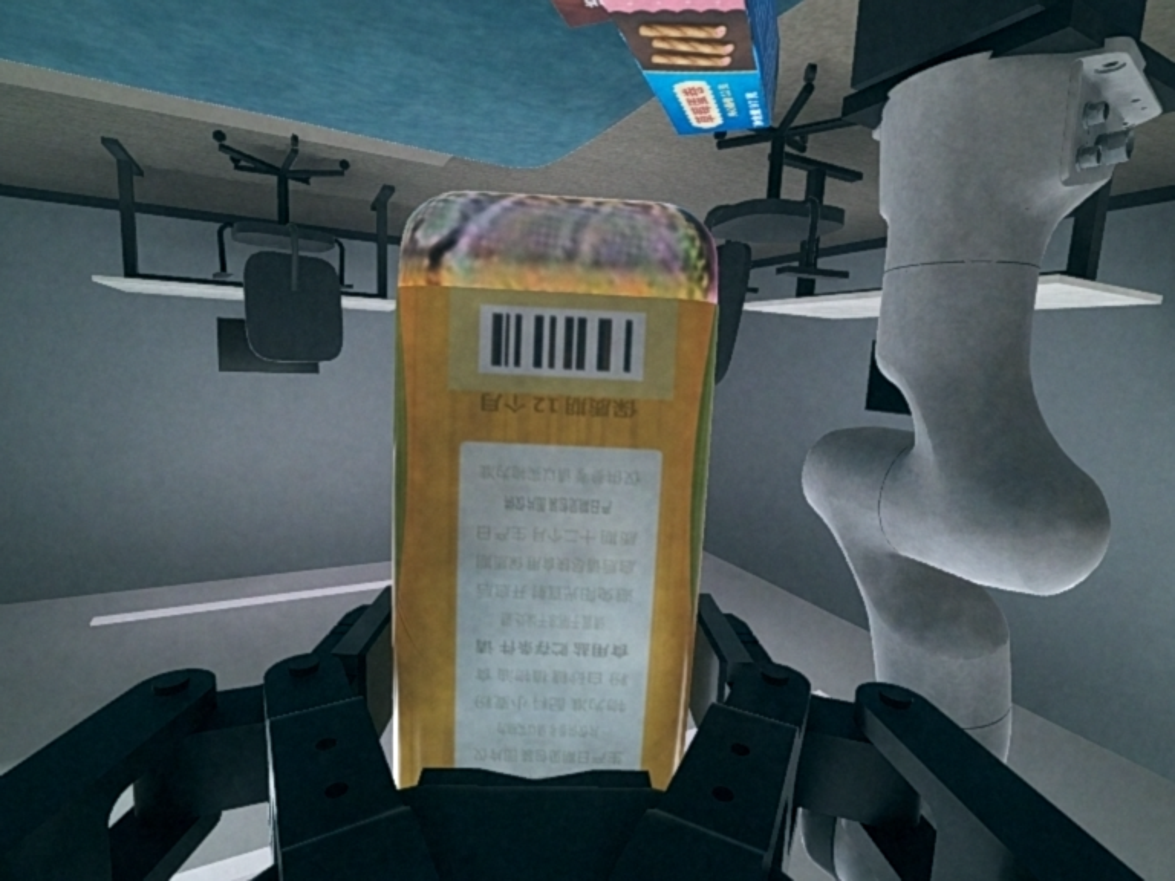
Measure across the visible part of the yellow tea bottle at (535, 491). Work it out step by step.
Physical span: about 5.5 cm
Edges: (393, 489), (706, 494)
Span in the image = sqrt((706 - 393)^2 + (494 - 489)^2) = 313 px
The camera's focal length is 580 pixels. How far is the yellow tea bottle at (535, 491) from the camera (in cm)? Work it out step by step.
Depth = focal length * physical span / span in the image = 580 * 5.5 / 313 = 10.2 cm
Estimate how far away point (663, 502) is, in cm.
10.0
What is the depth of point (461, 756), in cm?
10.5
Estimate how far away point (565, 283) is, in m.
0.095
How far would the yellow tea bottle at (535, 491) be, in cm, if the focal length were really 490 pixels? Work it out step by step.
Depth = focal length * physical span / span in the image = 490 * 5.5 / 313 = 8.6 cm
